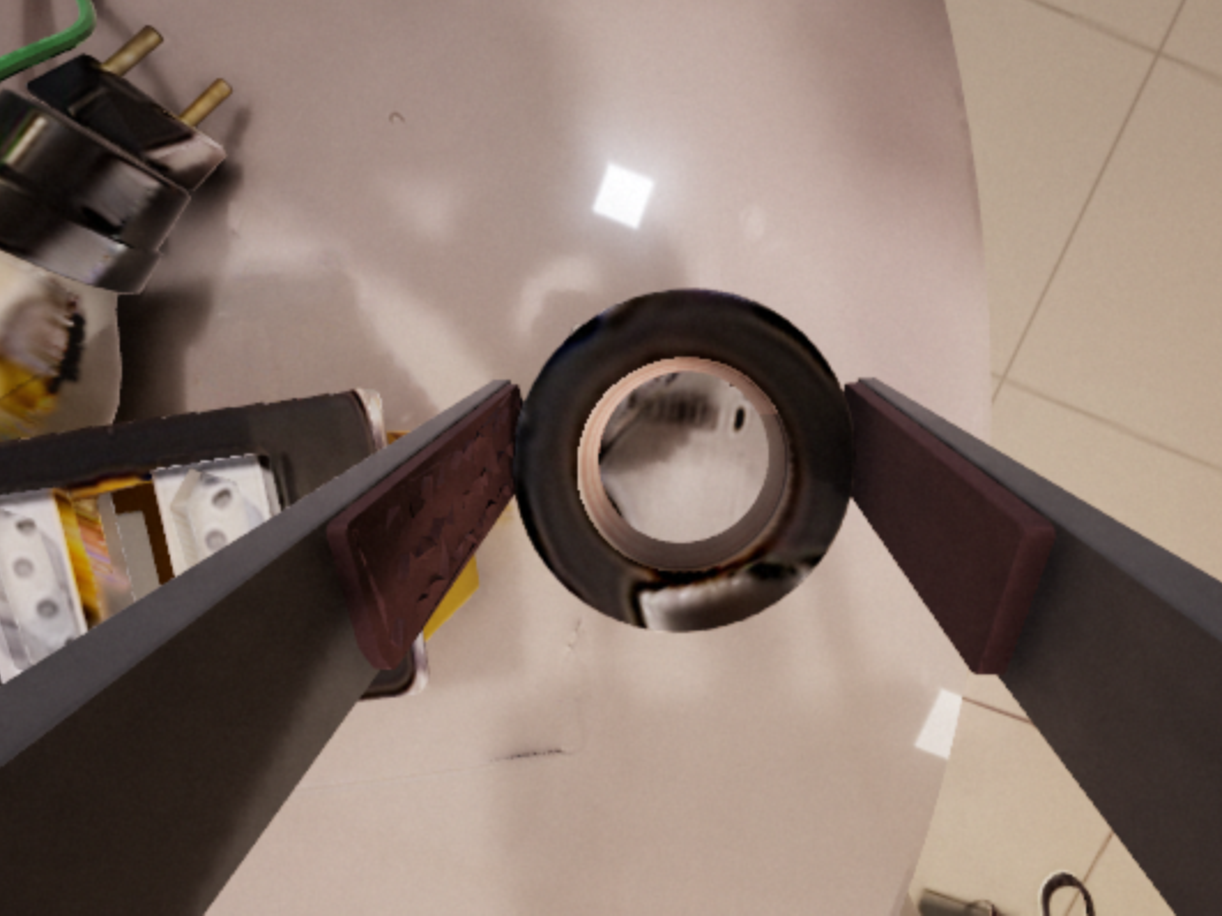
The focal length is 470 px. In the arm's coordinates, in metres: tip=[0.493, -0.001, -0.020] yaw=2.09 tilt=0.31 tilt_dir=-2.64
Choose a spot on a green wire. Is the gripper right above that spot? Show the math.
Green wire: at (14, 63)
Spot straight below the gripper: (681, 422)
Error right in the image ≈ -0.159 m
Error up in the image ≈ 0.086 m
Image right, in the arm's axes = (cos(yaw), sin(yaw)) = (cos(2.09), sin(2.09)) = (-0.496, 0.868)
Image up, in the arm's axes = (-sin(yaw), cos(yaw)) = (-0.868, -0.496)
Move = error right × image right + error up × image up = -0.159 × (-0.496, 0.868) + 0.086 × (-0.868, -0.496) = (0.004, -0.181) m
New position = tip + move = (0.493, -0.001) + (0.004, -0.181) = (0.497, -0.182) m
Length of the move = √(0.004² + (-0.181)²) = 0.181 m
Lined up (within 0.02 m)? 0.181 ≥ 0.02, so no
